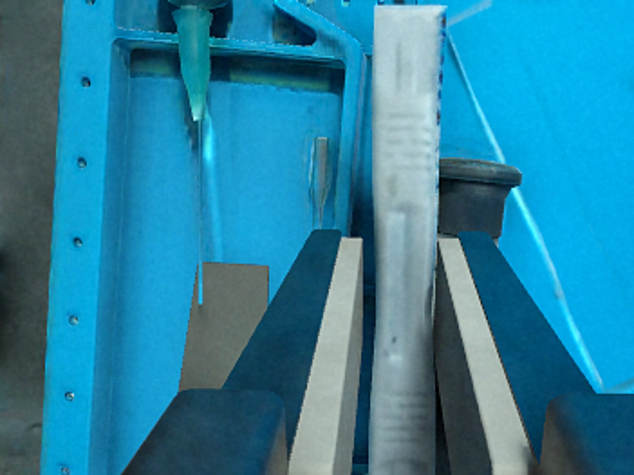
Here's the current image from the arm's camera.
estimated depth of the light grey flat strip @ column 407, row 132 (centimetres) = 8
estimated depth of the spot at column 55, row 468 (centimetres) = 12
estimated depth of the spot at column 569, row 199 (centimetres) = 11
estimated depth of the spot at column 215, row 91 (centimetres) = 12
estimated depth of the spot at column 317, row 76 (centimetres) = 12
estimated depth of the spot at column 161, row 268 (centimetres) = 13
